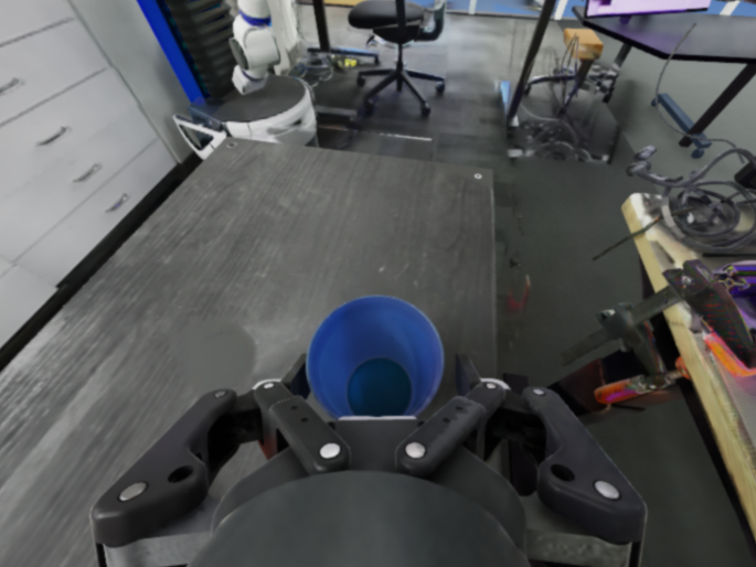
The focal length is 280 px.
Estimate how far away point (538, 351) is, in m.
1.04
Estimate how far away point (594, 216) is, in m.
1.45
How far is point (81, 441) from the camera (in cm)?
19.8
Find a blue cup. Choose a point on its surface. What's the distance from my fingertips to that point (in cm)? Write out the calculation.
Where the fingertips would meet: at (384, 361), depth ≈ 18.6 cm
Blue cup: at (385, 366), depth ≈ 23.0 cm
Ahead = object depth − fingertip depth = 23.0 − 18.6 = 4.4 cm
Right of the fingertips ≈ -0.1 cm
Down from the fingertips ≈ 1.8 cm
Distance = √(ahead² + right² + down²) = √(4.4² + (-0.1)² + 1.8²) = 4.8 cm
